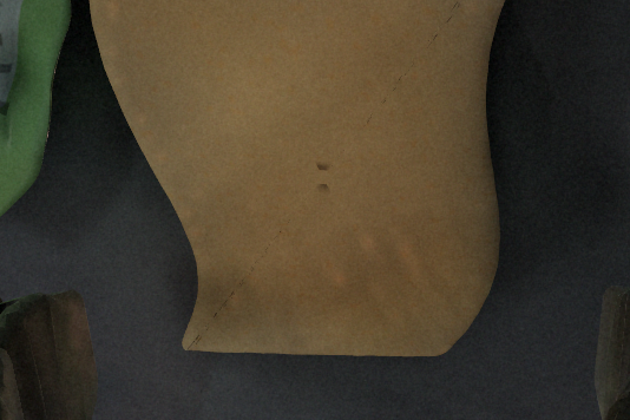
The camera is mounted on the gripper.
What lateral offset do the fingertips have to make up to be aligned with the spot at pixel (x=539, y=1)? 4.2 cm right
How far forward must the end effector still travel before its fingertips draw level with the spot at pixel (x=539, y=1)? 1.1 cm
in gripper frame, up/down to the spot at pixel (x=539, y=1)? 6.9 cm up
